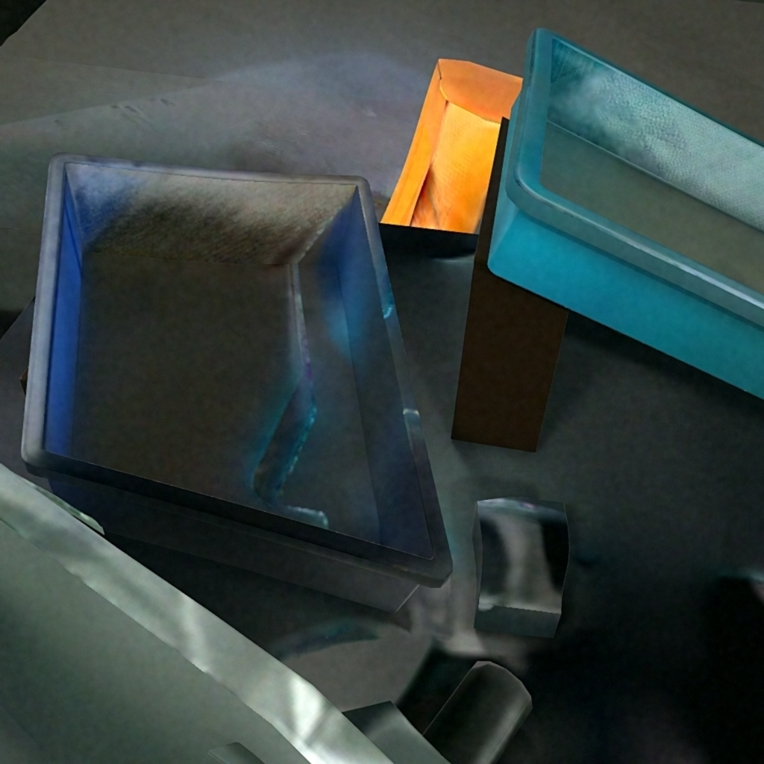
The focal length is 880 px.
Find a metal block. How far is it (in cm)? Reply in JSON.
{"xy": [515, 597], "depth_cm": 45.9}
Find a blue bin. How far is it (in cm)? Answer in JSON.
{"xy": [236, 325], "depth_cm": 59.2}
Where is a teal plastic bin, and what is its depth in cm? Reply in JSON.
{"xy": [662, 217], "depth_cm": 60.0}
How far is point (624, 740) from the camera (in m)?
0.434
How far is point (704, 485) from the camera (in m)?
0.556
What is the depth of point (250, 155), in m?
2.011
